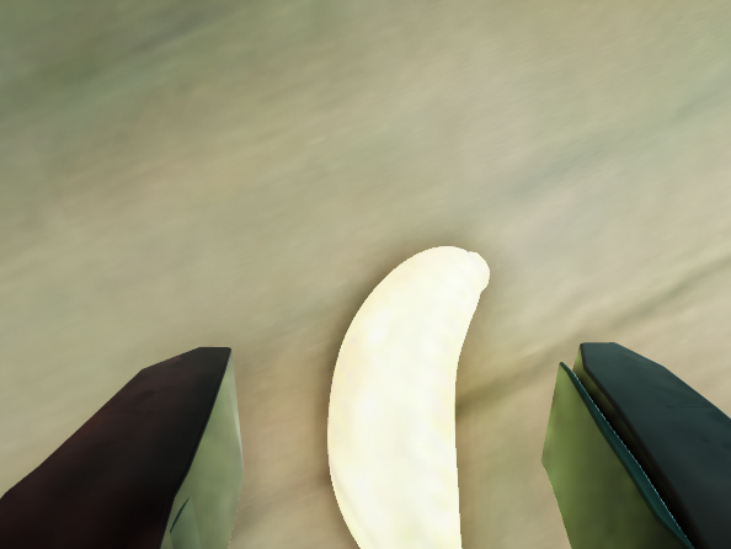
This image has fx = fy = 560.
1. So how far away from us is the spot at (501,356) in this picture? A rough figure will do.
12 centimeters
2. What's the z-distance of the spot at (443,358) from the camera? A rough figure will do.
10 centimeters
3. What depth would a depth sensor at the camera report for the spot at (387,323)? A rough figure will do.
10 centimeters
